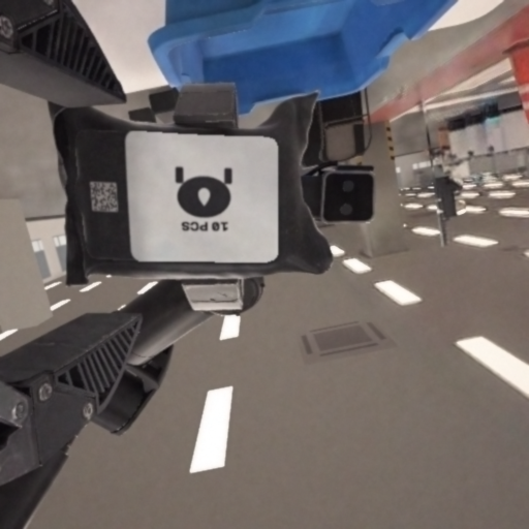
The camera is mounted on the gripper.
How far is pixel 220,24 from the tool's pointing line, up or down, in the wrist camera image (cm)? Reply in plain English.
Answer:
It's 12.3 centimetres up.
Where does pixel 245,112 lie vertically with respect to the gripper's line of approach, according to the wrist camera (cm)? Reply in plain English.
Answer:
Move 12.6 centimetres up.
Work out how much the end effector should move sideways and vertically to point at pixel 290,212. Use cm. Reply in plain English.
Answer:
You'd go 7.5 centimetres to the right and 0.0 centimetres down.
